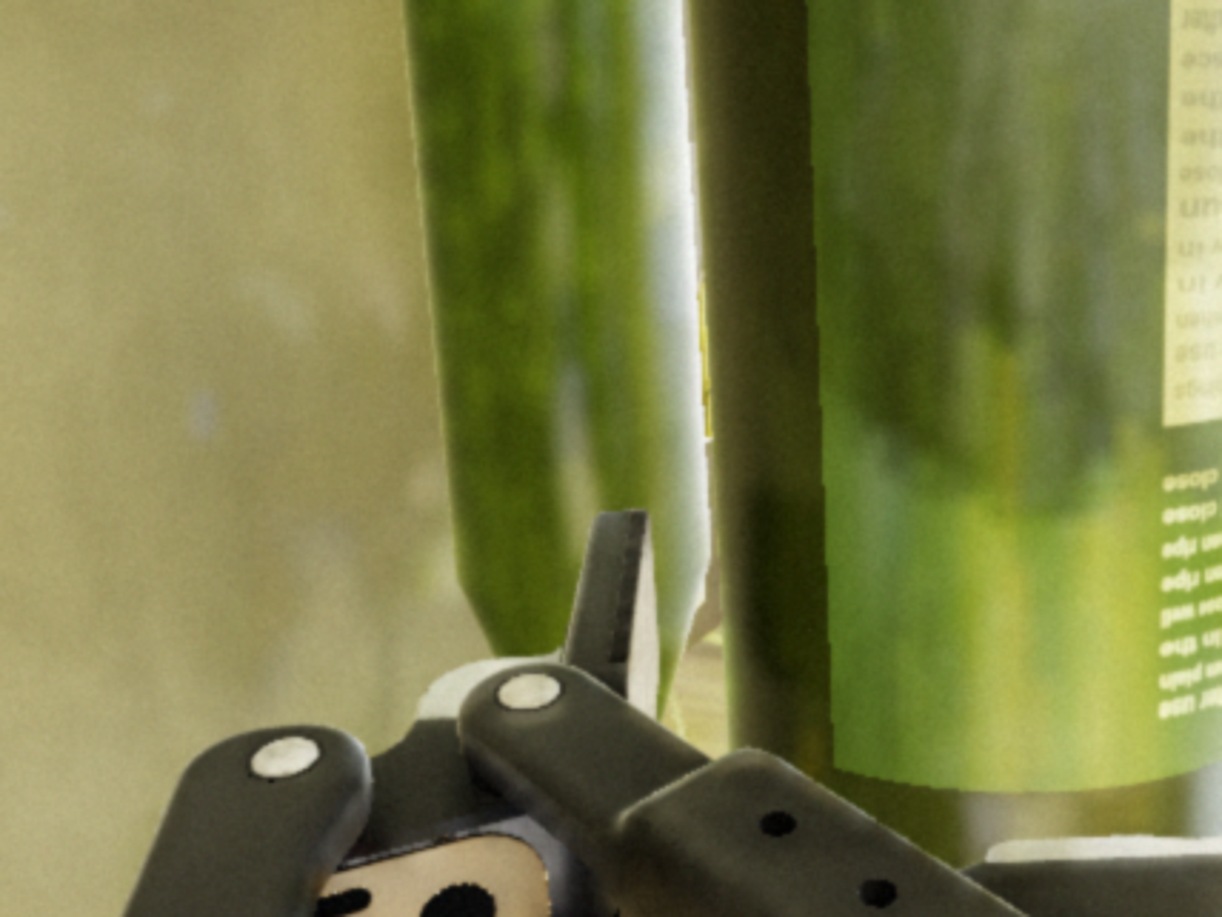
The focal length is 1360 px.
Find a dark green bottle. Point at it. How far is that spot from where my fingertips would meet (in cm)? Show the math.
Where the fingertips would meet: pixel (1000, 515), depth ≈ 17.0 cm
Dark green bottle: pixel (532, 287), depth ≈ 26.9 cm
Forward = object depth - fingertip depth = 26.9 - 17.0 = 9.9 cm
Right of the fingertips ≈ -7.6 cm
Down from the fingertips ≈ -4.0 cm
Total distance = √(forward² + right² + down²) = √(9.9² + (-7.6)² + (-4.0)²) = 13.1 cm
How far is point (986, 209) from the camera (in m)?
0.123
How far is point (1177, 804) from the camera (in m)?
0.138
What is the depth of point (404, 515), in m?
0.427
